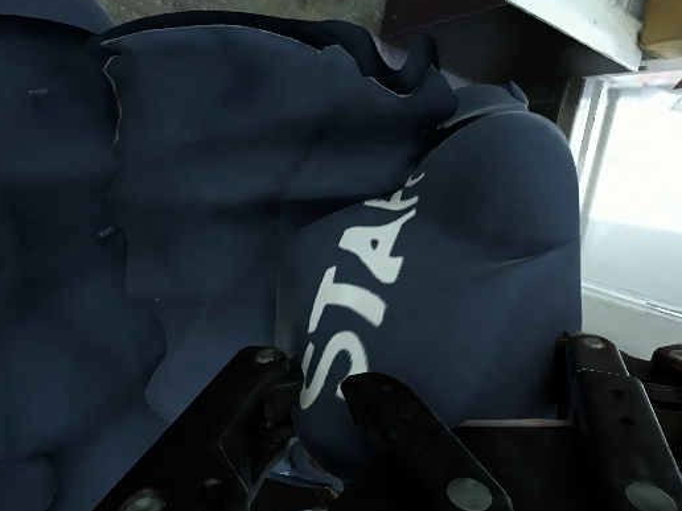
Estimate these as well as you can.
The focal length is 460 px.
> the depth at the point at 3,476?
About 14.8 cm.
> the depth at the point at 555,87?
About 153.4 cm.
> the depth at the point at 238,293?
About 18.4 cm.
